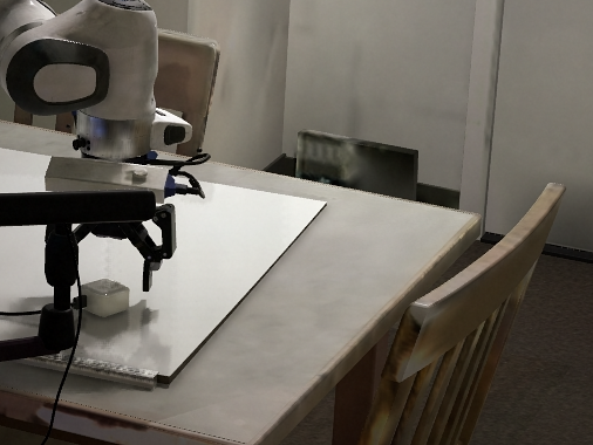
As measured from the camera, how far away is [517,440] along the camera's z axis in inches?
166.78

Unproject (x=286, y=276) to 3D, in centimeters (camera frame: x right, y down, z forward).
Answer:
(-1.2, 6.5, 291.4)

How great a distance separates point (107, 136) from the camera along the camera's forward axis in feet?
8.850

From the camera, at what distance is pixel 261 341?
2737mm

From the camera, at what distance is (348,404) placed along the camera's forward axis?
316.3 cm

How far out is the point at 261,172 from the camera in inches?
127.57

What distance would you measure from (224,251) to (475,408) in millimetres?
362

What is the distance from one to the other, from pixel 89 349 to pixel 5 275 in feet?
0.761

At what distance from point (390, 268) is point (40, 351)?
0.741 meters

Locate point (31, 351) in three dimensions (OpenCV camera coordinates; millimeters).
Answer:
(-251, 122, 2305)

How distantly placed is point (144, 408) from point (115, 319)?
213 millimetres

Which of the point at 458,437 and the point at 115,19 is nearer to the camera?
the point at 115,19

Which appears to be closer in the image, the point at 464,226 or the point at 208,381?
the point at 208,381

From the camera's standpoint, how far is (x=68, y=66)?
2.632 m

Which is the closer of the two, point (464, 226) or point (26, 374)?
point (26, 374)

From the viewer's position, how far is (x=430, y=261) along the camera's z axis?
2984mm

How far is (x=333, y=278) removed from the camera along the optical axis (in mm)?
2919
